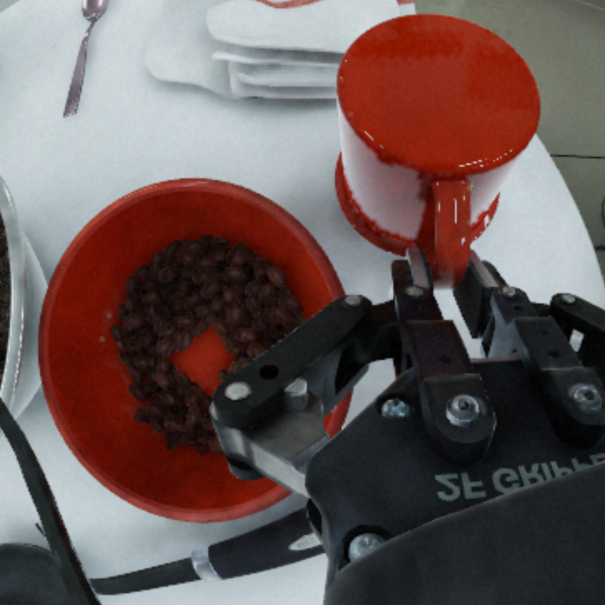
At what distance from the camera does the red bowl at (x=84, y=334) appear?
about 205 mm
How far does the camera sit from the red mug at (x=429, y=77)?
about 120 mm
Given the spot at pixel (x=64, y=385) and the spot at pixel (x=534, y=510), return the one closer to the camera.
the spot at pixel (x=534, y=510)
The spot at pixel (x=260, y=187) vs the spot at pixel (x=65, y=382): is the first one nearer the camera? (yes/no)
no
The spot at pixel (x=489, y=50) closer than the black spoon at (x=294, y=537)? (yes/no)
yes
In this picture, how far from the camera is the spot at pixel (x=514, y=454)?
about 66 mm
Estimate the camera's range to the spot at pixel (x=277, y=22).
about 204 mm
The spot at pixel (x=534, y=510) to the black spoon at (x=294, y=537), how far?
about 182 mm
